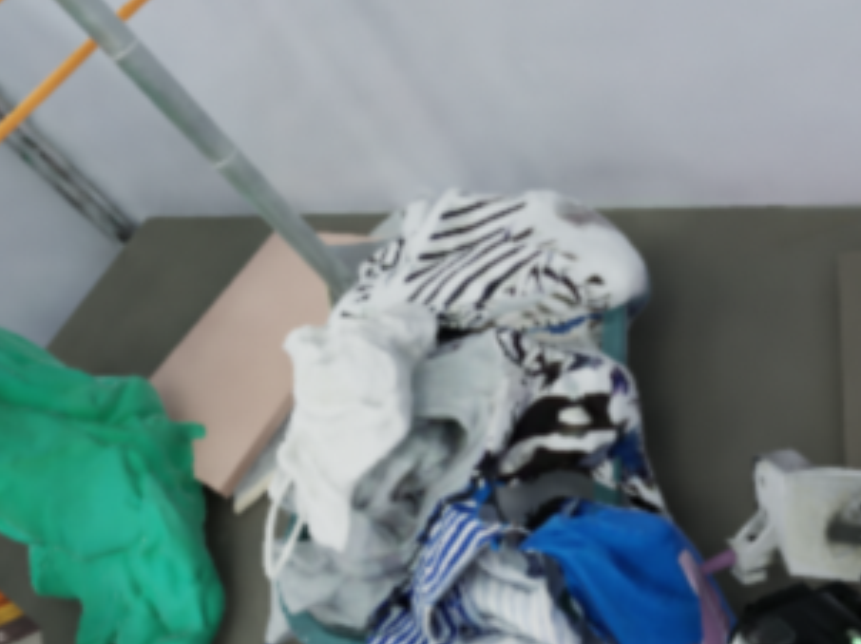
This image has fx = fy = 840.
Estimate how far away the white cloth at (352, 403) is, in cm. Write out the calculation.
True size ≈ 15.1 cm
Endpoints: (338, 552), (361, 316)
Size in pixels = √((361 − 338)² + (552 − 316)²) = 237 px
Depth = focal length × true size / size in pixels = 840 × 15.1 / 237 = 53.5 cm
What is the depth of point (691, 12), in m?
0.618
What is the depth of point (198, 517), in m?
0.749
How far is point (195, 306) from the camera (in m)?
1.041
